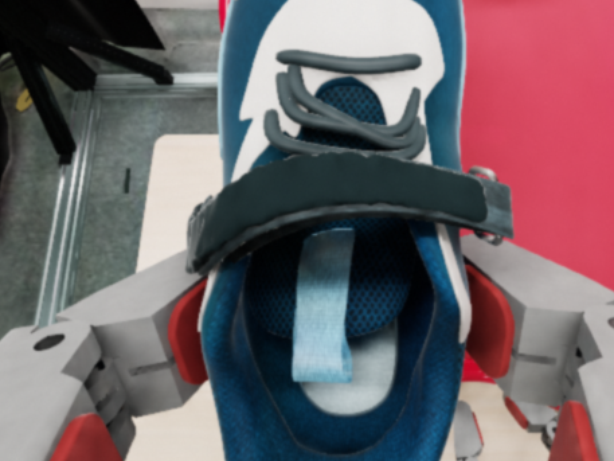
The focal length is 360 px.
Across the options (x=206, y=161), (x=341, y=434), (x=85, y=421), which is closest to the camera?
(x=85, y=421)

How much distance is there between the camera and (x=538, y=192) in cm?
19.1

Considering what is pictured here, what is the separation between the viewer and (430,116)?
0.100 metres

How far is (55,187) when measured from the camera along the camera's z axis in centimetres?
144.2

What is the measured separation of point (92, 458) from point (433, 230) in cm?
8.3

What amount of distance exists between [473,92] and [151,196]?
1.883 ft

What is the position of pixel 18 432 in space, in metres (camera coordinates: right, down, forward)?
(-0.050, 0.036, 0.075)

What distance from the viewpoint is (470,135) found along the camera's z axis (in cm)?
19.2

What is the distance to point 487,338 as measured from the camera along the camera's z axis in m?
0.101

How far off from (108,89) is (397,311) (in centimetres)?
159.8

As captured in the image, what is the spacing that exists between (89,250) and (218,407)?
142.5cm

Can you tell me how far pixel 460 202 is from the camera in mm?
69

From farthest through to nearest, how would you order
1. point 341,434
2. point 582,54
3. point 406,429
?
point 582,54 → point 341,434 → point 406,429

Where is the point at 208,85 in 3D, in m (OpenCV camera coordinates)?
(-0.328, -0.520, 1.383)

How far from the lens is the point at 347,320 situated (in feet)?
0.370

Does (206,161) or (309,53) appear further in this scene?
(206,161)

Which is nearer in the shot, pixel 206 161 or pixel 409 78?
pixel 409 78

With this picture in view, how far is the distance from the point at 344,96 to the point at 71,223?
1.439 m

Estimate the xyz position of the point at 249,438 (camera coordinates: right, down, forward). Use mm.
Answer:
(-14, 56, 102)

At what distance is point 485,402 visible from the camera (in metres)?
0.484

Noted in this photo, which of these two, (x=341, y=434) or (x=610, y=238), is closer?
(x=341, y=434)

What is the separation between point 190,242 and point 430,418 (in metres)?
0.078

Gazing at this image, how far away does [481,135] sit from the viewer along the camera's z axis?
7.51 inches
